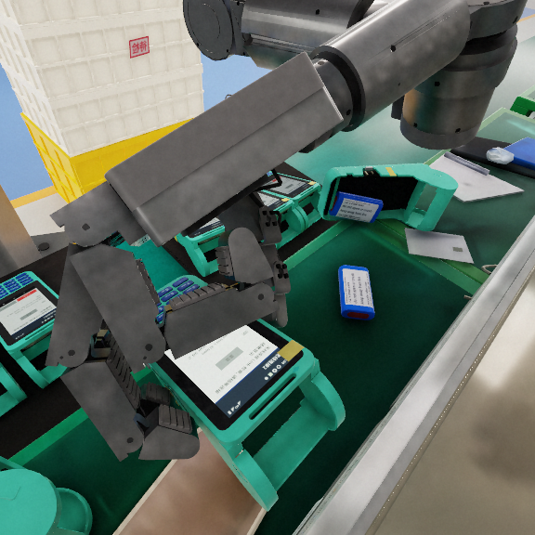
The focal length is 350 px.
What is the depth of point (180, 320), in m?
0.145
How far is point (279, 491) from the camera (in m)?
0.271
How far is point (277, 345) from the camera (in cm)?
22.6
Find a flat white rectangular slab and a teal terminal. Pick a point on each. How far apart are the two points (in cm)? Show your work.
Flat white rectangular slab: pixel (476, 185), depth ≈ 58.5 cm
Teal terminal: pixel (201, 382), depth ≈ 21.1 cm
Difference in the image plane ≈ 44.9 cm
Depth difference = 58.5 − 21.1 = 37.4 cm
Distance = √(difference in the image plane² + depth difference²) = √(44.9² + 37.4²) = 58.4 cm
